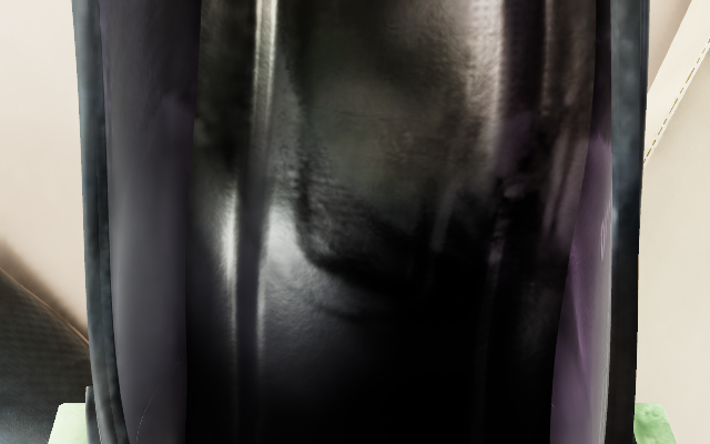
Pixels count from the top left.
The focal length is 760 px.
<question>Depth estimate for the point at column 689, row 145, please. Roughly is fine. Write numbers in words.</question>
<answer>Ten inches</answer>
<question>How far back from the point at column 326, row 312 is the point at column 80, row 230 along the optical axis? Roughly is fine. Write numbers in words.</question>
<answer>Eight inches</answer>
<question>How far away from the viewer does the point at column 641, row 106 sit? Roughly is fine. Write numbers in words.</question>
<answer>Four inches</answer>
